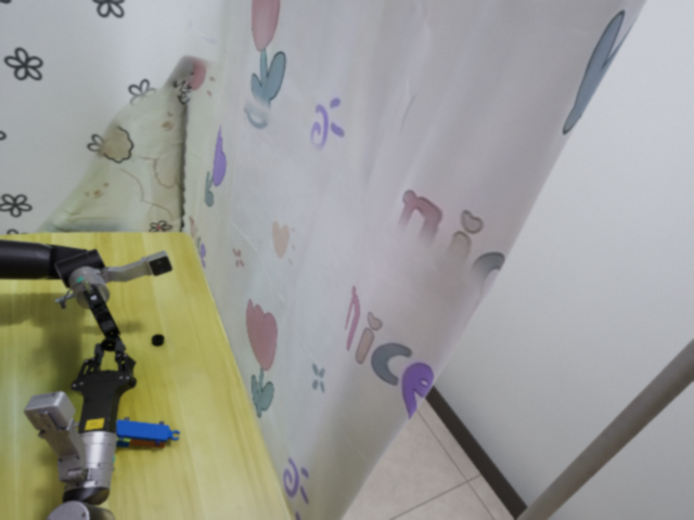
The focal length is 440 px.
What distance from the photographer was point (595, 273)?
4.679ft

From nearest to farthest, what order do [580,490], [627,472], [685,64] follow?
[685,64], [627,472], [580,490]

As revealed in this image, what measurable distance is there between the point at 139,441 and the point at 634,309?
1363 millimetres

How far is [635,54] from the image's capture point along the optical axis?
128.5 cm

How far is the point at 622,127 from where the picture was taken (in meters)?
1.328

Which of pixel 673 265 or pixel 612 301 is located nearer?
pixel 673 265

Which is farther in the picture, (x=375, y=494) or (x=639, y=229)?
(x=375, y=494)

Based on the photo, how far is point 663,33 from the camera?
122.6 cm

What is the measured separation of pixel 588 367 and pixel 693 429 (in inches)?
12.17

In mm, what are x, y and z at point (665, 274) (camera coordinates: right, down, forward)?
(904, 42, 1263)

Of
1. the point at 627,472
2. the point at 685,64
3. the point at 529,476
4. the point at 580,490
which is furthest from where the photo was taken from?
the point at 529,476

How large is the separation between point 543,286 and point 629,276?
28.8cm

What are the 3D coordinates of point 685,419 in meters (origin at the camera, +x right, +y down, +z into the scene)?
(0.950, 0.448, 1.246)

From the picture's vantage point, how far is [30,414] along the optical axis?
0.542 meters

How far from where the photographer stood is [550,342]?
62.09 inches

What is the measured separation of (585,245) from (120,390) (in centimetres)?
138.0

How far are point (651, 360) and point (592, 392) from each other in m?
0.226

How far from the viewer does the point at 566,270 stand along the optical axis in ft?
4.946

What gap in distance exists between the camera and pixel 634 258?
4.352ft

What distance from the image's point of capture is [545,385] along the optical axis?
160.3cm

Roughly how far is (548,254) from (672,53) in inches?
26.35

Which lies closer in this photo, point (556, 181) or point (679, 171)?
point (679, 171)

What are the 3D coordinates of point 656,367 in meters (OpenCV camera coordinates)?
(0.904, 0.315, 1.299)
